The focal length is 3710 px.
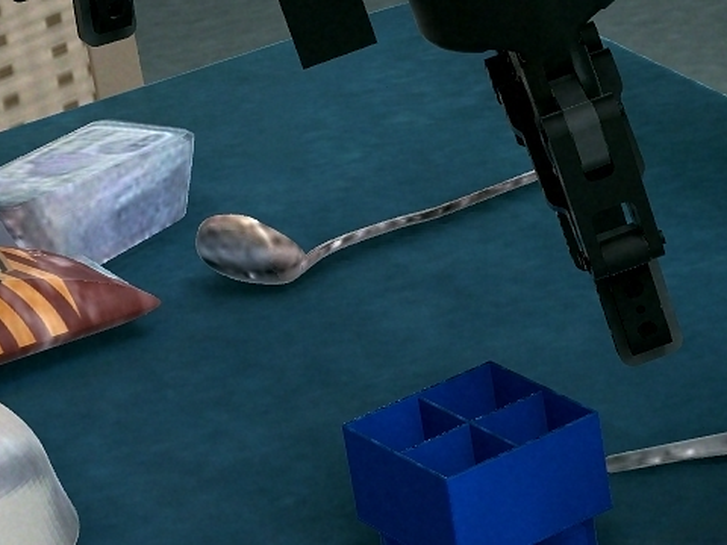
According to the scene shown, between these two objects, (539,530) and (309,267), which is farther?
(309,267)

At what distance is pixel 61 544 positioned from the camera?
52.40 inches

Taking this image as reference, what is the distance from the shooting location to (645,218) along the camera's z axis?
46.80 inches

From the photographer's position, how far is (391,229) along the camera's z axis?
5.086ft

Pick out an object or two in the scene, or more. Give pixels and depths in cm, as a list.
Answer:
- translucent plastic container (79, 179): 156.8 cm
- bent spoon (259, 249): 151.0 cm

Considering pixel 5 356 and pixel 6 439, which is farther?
pixel 5 356

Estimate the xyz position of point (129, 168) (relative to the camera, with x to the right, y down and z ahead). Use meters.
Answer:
(-0.100, -0.044, 1.582)

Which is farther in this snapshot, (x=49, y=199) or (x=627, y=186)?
(x=49, y=199)

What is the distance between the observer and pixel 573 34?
1194 mm

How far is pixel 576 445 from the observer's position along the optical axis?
124.9 centimetres

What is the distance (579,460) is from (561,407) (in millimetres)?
25

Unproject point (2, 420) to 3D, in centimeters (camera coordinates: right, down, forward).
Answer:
(-13.0, 5.3, 133.5)

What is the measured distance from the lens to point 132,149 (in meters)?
1.593

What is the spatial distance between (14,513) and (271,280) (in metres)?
0.237

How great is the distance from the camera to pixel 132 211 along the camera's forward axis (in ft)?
5.210

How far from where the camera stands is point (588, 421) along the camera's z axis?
1.250m

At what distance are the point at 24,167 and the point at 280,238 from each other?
14.0 centimetres

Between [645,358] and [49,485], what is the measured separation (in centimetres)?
23.4
